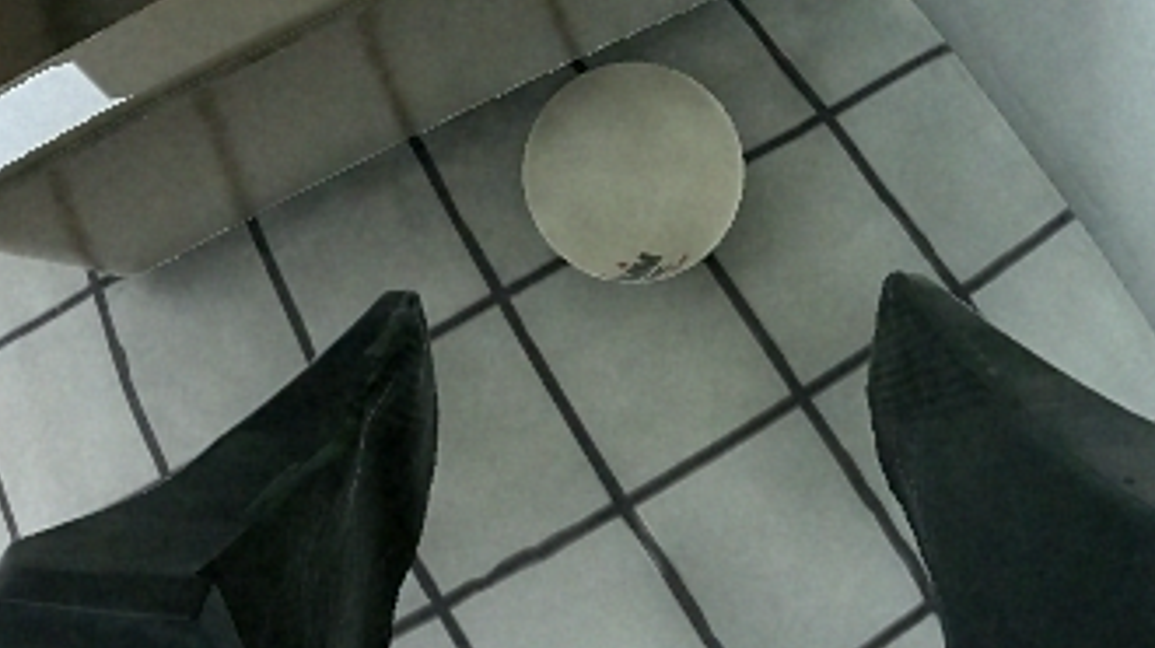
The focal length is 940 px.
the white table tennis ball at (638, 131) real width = 1.5 inches
